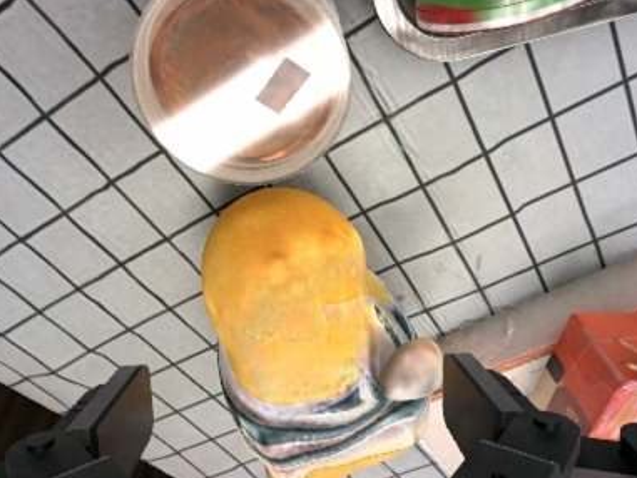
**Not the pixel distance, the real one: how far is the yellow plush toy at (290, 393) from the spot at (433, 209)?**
Roughly 137 millimetres

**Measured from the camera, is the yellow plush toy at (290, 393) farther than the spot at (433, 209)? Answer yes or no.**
No

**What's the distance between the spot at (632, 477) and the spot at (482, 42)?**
Roughly 190 millimetres

